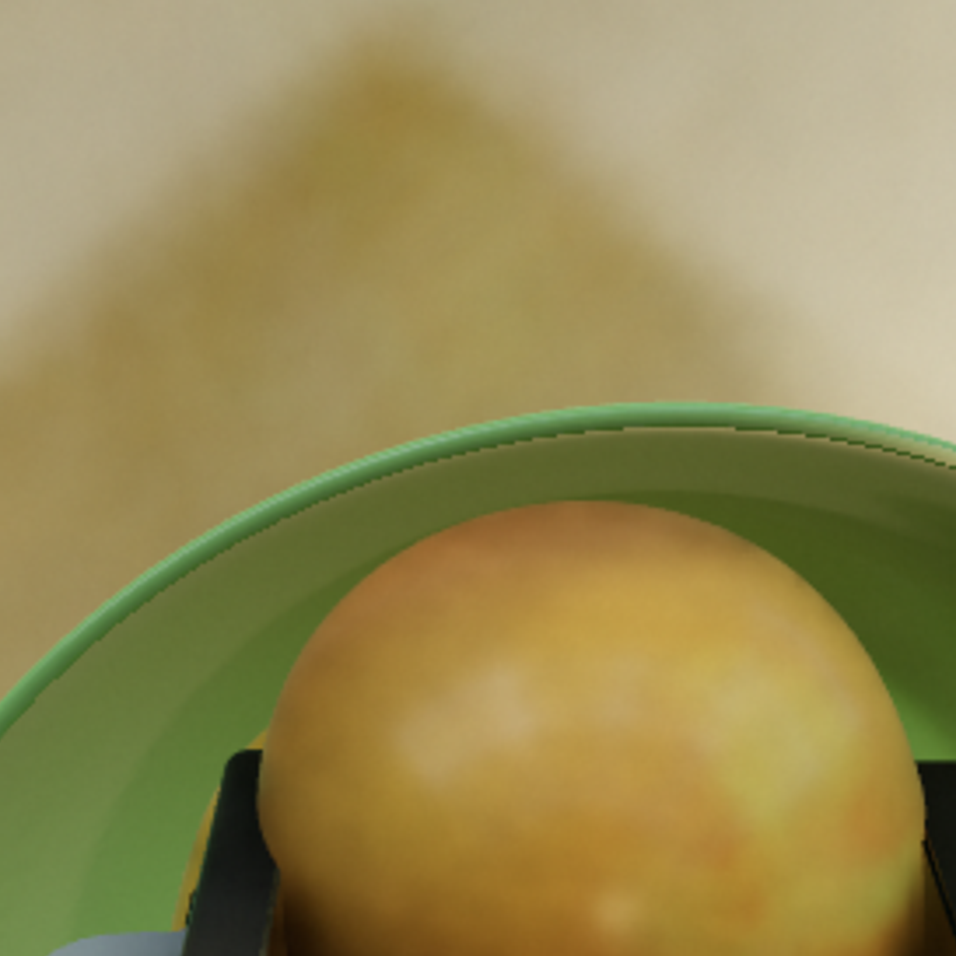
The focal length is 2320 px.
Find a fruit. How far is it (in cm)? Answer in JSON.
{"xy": [709, 929], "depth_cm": 17.1}
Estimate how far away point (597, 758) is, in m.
0.172
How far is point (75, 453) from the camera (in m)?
0.276
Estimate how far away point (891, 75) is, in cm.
27.0
